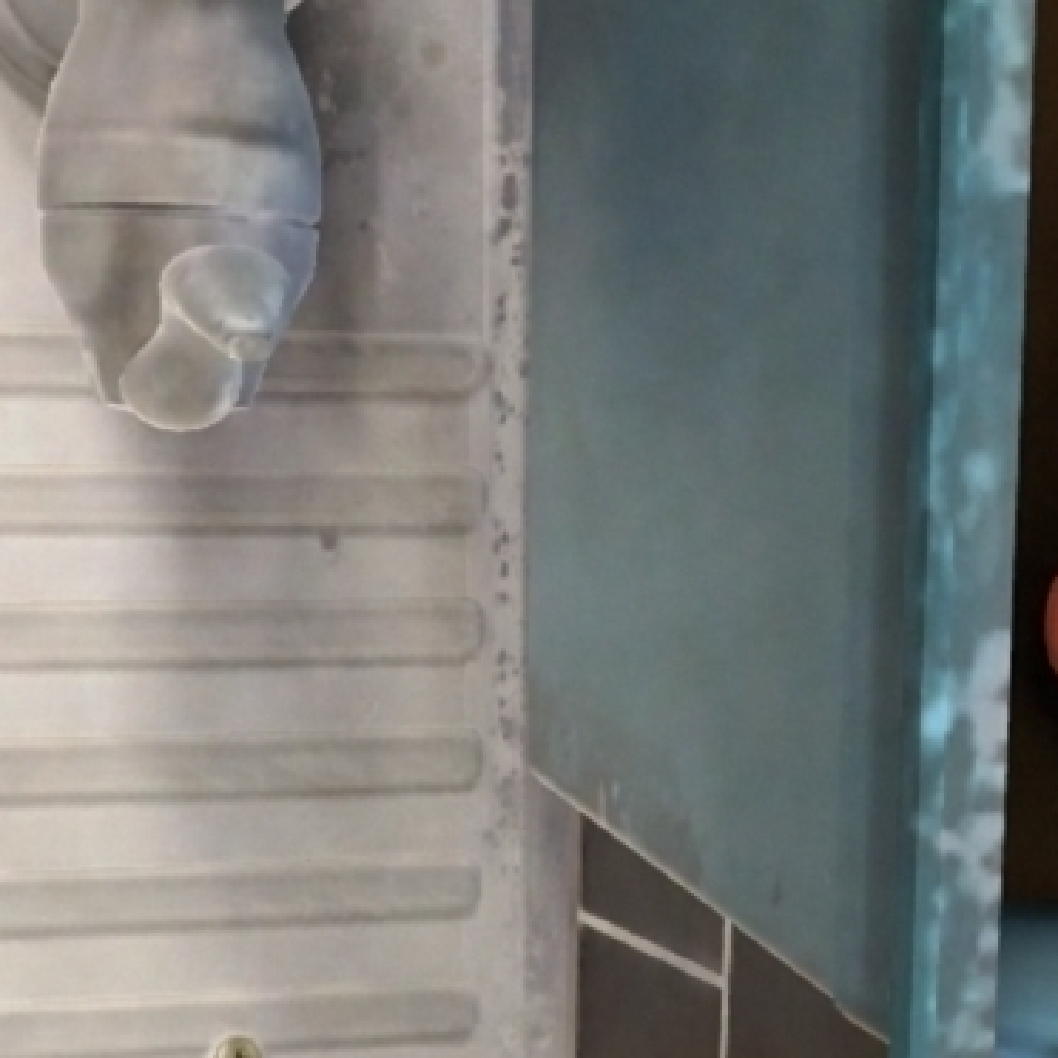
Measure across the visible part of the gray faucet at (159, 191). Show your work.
Physical size ≈ 3.2 cm
Edge pixels: (37, 163), (312, 226)
Size in the image = sqrt((312 - 37)^2 + (226 - 163)^2) = 282 px
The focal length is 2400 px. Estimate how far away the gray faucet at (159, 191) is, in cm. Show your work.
Depth = focal length * physical size / size in the image = 2400 * 3.2 / 282 = 27.2 cm
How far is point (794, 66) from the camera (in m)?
0.204
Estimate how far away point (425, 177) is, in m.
0.329
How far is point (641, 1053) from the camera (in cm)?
32.6
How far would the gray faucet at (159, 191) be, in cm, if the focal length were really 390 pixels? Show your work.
Depth = focal length * physical size / size in the image = 390 * 3.2 / 282 = 4.4 cm
